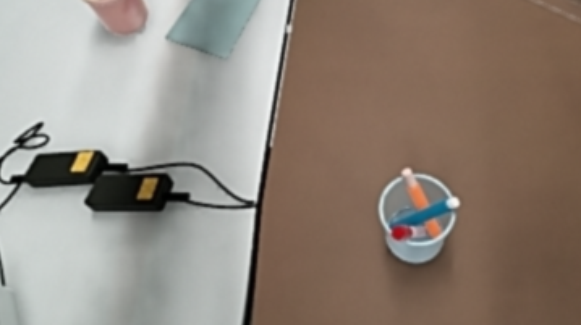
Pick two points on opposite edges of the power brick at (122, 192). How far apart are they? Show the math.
Physical span ≈ 11.2 cm
Edges: (89, 192), (163, 192)
Span in the image = 163 - 89 = 74 px
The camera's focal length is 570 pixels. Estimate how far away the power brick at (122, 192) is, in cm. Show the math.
Distance from the camera = focal length * physical span / span in the image = 570 * 11.2 / 74 = 86.3 cm
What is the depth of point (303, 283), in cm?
76.1
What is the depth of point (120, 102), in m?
0.953
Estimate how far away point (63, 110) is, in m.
0.955
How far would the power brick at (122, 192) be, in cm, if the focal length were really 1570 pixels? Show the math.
Distance from the camera = focal length * physical span / span in the image = 1570 * 11.2 / 74 = 237.6 cm
